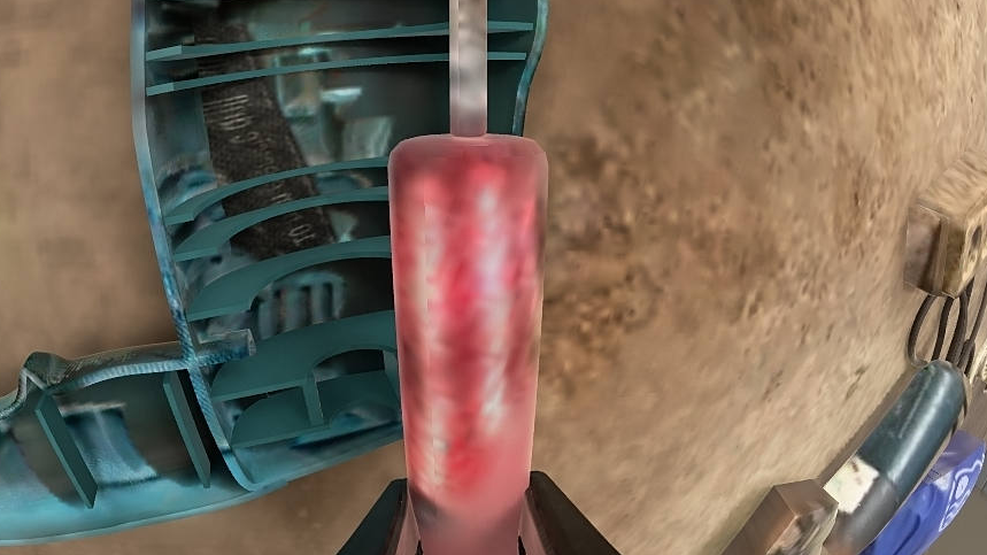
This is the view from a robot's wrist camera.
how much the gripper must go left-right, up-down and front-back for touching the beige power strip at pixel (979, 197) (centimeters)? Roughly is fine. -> right: 32 centimetres, then up: 6 centimetres, then forward: 13 centimetres
